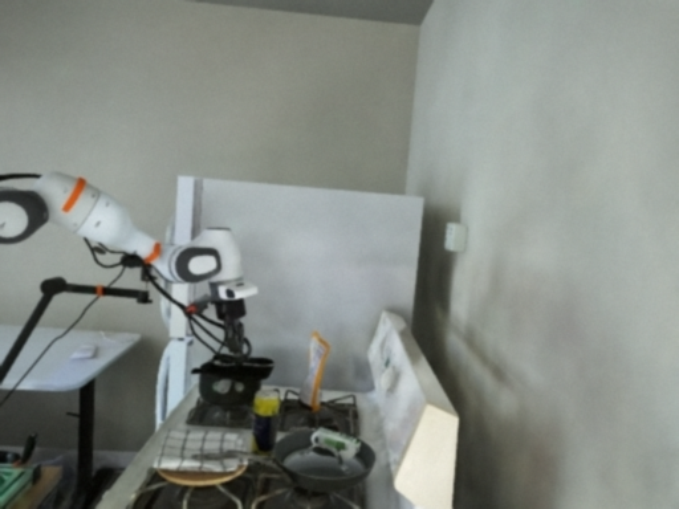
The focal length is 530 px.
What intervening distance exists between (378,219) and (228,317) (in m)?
0.555

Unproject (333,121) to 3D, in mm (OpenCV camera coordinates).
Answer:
(-31, -686, 2746)

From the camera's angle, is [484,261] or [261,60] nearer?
[484,261]

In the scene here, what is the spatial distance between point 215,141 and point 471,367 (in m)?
1.869

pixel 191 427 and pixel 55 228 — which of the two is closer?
pixel 191 427

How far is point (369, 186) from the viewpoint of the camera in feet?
9.161

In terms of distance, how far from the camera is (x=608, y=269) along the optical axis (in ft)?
2.485

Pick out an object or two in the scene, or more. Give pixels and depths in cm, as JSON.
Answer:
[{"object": "dark grey pan", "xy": [322, 483], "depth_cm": 97.9}, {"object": "food pouch", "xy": [316, 351], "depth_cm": 141.7}]

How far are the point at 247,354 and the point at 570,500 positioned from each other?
0.797 m

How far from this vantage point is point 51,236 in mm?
2710

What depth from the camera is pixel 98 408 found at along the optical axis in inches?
110.80

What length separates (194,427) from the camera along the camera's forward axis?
52.49 inches

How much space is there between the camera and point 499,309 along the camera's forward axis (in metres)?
1.202

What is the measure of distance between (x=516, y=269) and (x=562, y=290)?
223mm

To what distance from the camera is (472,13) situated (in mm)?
1656

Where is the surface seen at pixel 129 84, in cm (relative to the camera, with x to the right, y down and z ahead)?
(-104.9, -85.0, 266.1)

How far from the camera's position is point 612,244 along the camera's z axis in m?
0.752

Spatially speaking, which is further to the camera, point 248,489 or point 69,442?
point 69,442
